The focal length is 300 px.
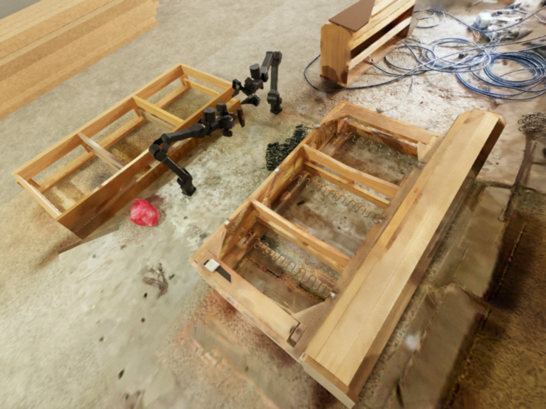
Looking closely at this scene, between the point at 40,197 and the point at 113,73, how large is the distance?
5.186 ft

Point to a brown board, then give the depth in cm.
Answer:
[353,17], 192.7 cm

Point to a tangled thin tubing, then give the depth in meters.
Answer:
(473, 45), 2.279 meters

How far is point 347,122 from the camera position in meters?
1.876

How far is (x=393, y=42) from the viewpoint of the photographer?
2.409 metres

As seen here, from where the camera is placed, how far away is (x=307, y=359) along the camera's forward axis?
88.1cm

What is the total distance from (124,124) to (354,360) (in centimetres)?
219.1

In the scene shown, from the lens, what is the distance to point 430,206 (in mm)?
1087

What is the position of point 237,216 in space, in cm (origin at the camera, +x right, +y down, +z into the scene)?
(-17.1, 5.7, 142.0)

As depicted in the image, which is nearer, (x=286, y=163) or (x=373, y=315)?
(x=373, y=315)

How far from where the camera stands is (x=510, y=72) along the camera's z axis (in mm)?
2030

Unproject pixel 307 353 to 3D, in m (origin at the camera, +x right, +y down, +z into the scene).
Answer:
(0.103, 0.448, 0.895)

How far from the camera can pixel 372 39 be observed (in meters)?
2.473

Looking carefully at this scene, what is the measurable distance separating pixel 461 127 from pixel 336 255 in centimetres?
78.0

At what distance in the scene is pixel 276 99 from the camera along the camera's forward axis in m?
1.997

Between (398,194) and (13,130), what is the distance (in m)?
2.913

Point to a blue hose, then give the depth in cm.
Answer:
[513, 87], 196.9 cm

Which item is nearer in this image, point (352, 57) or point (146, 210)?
point (146, 210)

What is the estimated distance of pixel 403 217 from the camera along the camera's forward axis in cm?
108.8

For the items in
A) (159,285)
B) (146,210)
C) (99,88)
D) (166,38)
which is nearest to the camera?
(159,285)
